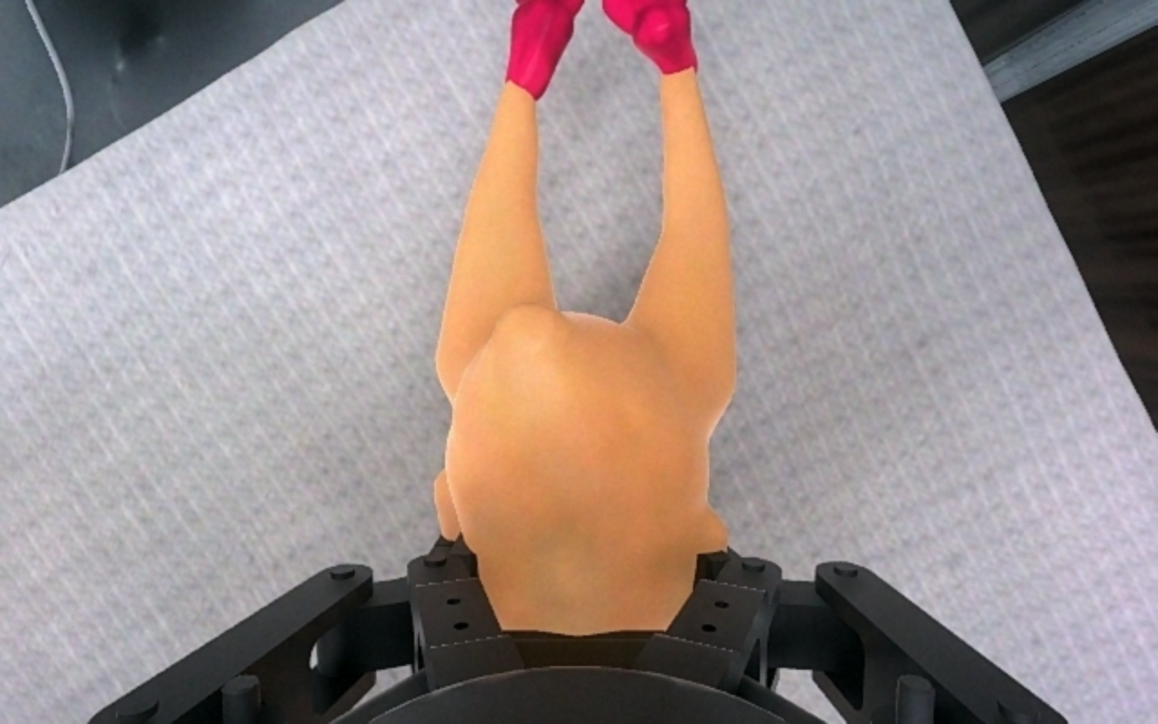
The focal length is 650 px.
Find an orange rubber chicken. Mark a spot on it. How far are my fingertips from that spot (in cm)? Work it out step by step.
Where the fingertips would meet: at (578, 547), depth ≈ 18.4 cm
Orange rubber chicken: at (637, 411), depth ≈ 13.2 cm
Ahead = object depth - fingertip depth = 13.2 - 18.4 = -5.2 cm
Right of the fingertips ≈ 1.2 cm
Down from the fingertips ≈ -4.2 cm
Total distance = √(ahead² + right² + down²) = √((-5.2)² + 1.2² + (-4.2)²) = 6.8 cm
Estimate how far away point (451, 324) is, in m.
0.17
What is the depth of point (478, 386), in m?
0.13
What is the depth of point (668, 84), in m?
0.17
